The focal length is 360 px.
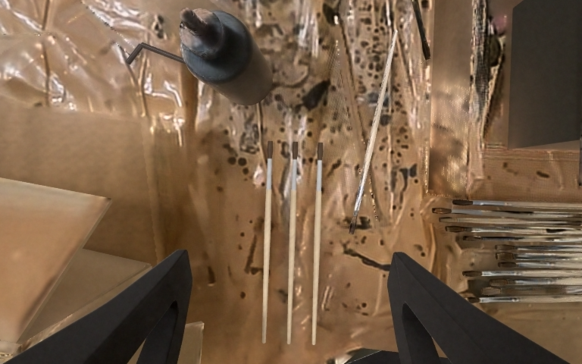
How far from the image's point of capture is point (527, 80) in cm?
22.9

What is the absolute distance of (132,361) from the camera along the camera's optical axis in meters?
0.20

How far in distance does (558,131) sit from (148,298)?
0.734 feet

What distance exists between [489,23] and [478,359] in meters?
0.25

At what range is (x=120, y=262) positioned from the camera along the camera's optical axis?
0.30 meters

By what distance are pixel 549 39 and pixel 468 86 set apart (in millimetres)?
52

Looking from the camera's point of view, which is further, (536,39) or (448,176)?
(448,176)

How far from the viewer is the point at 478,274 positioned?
31.6 cm

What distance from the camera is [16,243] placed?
0.662 feet

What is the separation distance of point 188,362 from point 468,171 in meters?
0.22

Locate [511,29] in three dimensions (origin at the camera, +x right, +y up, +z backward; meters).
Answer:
(0.151, 0.104, -0.248)

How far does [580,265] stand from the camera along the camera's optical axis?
315 millimetres

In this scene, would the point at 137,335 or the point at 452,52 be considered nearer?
the point at 137,335

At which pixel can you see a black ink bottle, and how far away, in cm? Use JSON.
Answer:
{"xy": [237, 54], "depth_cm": 21.9}

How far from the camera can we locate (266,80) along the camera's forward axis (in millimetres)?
288

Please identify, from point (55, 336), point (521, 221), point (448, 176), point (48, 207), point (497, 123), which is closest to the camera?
point (55, 336)

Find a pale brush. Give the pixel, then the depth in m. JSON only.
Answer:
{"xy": [292, 193], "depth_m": 0.315}

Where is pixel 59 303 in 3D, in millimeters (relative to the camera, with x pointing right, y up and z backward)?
(-135, -71, -211)

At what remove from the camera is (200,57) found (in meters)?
0.21
